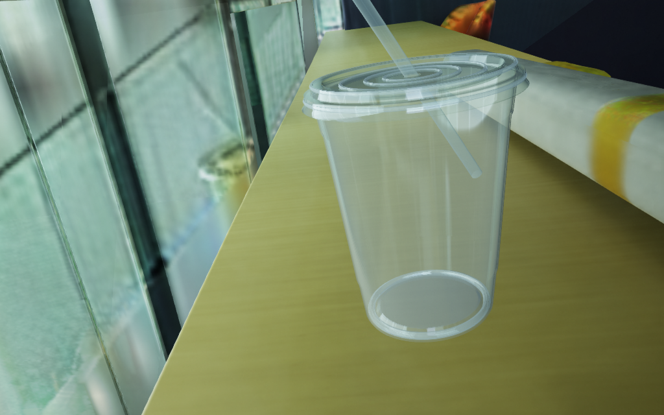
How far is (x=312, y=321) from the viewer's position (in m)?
0.261

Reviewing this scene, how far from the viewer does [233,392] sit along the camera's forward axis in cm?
21.9

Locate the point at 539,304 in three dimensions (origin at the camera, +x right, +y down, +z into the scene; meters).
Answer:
(0.103, 0.048, 0.250)

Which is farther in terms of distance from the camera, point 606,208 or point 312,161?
point 312,161

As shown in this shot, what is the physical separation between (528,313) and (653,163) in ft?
0.337

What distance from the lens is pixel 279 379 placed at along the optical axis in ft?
0.732

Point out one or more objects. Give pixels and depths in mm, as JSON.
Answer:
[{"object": "drinking straw", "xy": [375, 17], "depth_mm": 198}, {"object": "clear plastic cup", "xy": [439, 89], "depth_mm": 179}]

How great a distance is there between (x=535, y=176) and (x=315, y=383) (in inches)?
10.73

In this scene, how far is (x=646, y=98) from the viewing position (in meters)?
0.301

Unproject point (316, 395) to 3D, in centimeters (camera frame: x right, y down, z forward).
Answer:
(-0.6, 7.9, 21.1)

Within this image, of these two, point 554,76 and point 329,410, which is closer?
point 329,410

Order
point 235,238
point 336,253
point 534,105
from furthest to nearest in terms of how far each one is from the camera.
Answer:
1. point 534,105
2. point 235,238
3. point 336,253

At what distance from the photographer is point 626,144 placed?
0.927 ft

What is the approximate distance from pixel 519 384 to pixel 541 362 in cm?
1.7

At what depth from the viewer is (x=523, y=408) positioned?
0.628 ft

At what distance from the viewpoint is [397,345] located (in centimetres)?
23.5

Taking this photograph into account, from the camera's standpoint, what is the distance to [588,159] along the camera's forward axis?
328 millimetres

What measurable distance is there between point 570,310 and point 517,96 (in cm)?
25.4
